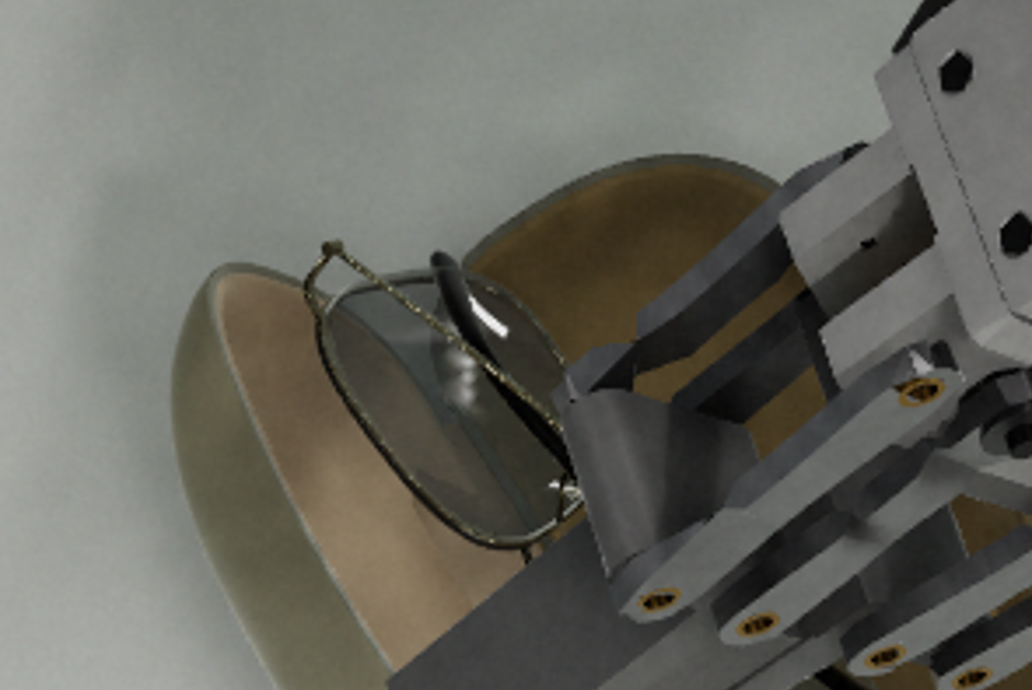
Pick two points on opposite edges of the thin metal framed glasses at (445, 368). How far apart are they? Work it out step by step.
Real span ≈ 5.9 cm
Endpoints: (363, 263), (564, 521)
Span in pixels = √((564 - 363)² + (521 - 263)²) = 327 px
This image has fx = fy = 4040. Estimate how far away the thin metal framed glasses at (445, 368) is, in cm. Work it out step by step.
Depth = focal length × real span / span in pixels = 4040 × 5.9 / 327 = 72.9 cm
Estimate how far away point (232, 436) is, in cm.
68.2
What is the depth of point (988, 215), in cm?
46.4
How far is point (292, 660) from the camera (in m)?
0.673
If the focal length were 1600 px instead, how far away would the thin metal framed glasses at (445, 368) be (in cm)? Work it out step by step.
Depth = focal length × real span / span in pixels = 1600 × 5.9 / 327 = 28.9 cm
